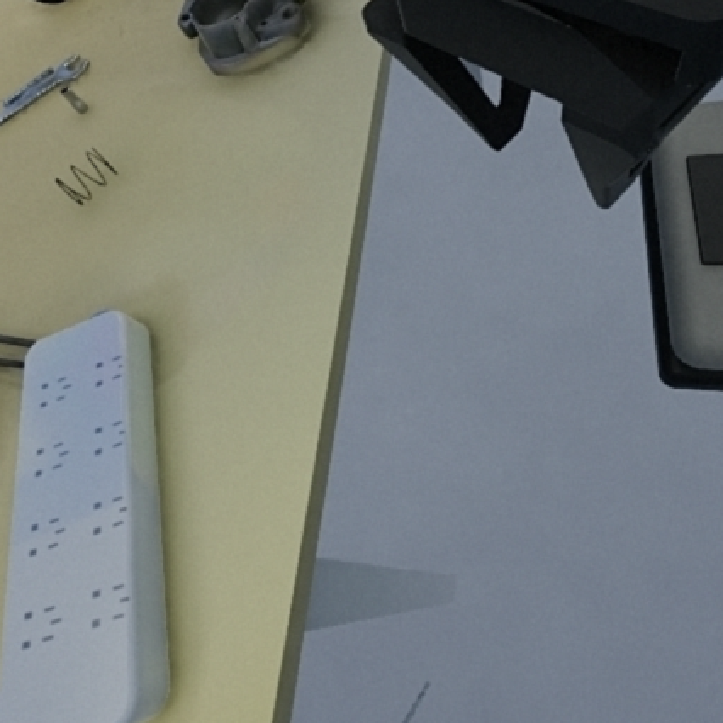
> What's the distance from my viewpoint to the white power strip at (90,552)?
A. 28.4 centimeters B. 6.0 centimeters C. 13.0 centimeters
A
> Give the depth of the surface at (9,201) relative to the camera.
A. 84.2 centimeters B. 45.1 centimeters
B
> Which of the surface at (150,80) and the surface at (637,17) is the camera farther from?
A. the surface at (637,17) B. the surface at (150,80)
B
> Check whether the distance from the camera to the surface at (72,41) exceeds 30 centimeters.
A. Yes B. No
A
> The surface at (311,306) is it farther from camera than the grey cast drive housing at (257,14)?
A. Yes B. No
B
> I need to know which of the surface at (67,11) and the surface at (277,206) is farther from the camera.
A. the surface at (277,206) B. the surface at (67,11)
B
